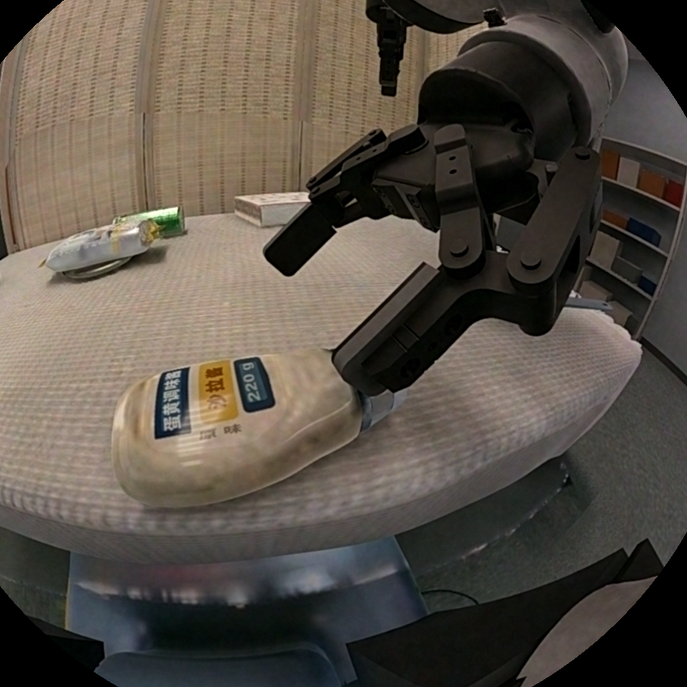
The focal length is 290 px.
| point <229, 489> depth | 99 mm |
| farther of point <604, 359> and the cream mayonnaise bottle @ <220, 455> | Point <604, 359> |
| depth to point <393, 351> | 71 mm |
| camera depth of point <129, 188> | 567 mm |
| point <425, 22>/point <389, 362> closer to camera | Point <389, 362> |
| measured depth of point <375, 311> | 75 mm |
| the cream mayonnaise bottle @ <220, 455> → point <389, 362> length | 75 mm |
